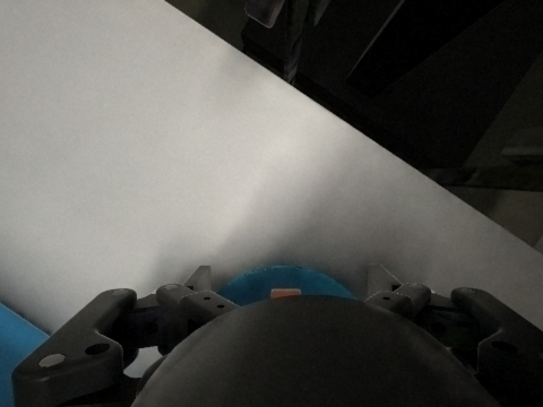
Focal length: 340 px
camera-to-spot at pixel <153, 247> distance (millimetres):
188
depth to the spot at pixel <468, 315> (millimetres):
124
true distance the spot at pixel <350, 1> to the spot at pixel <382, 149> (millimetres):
640
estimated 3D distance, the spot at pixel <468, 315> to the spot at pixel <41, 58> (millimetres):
233
